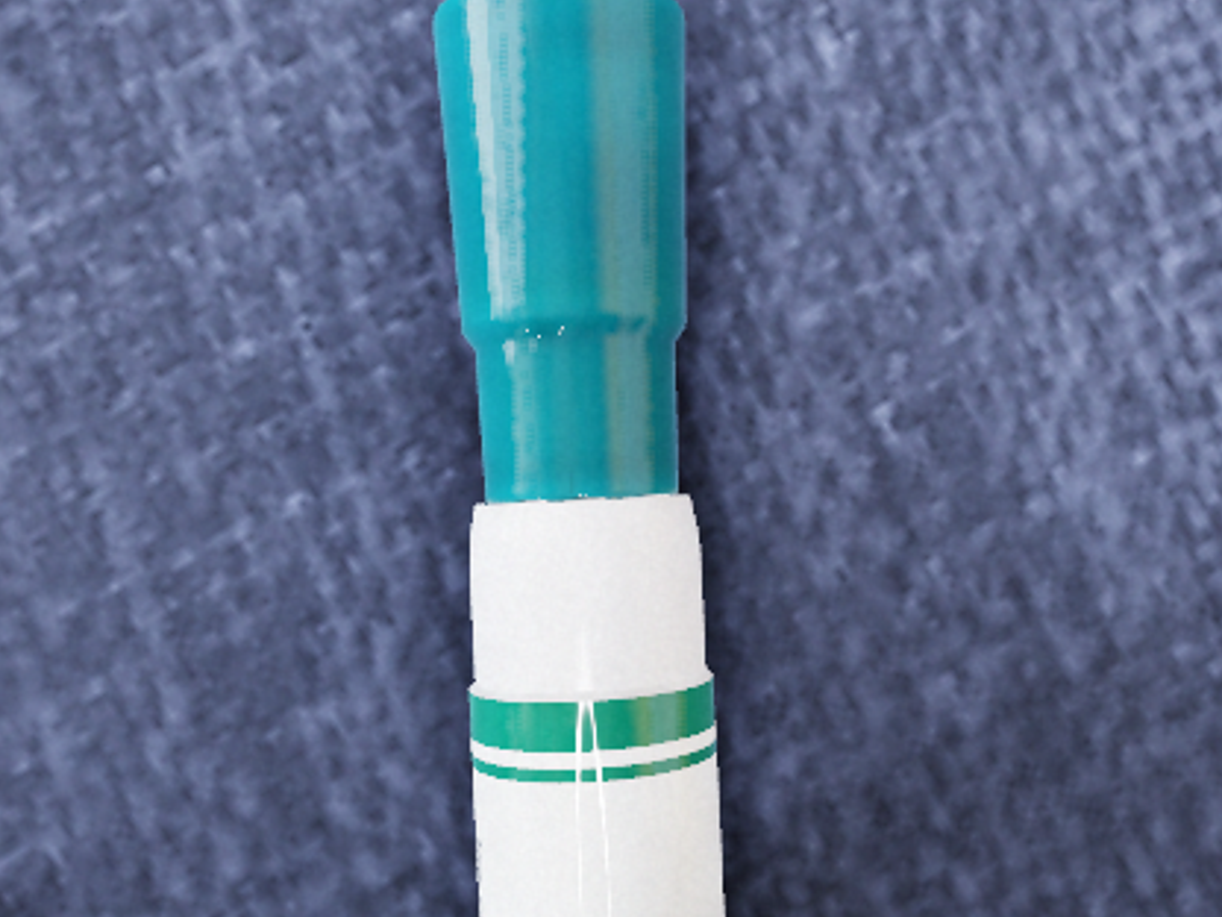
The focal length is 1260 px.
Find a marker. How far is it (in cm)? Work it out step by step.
Location: (583, 662)
Opposite edges: (479, 861), (719, 850)
Size in the image = √((719 - 479)² + (861 - 850)²) = 240 px
Physical size ≈ 1.7 cm
Distance = focal length × physical size / size in the image = 1260 × 1.7 / 240 = 8.9 cm
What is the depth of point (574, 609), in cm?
8.2
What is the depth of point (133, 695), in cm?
9.8
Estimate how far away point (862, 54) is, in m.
0.101
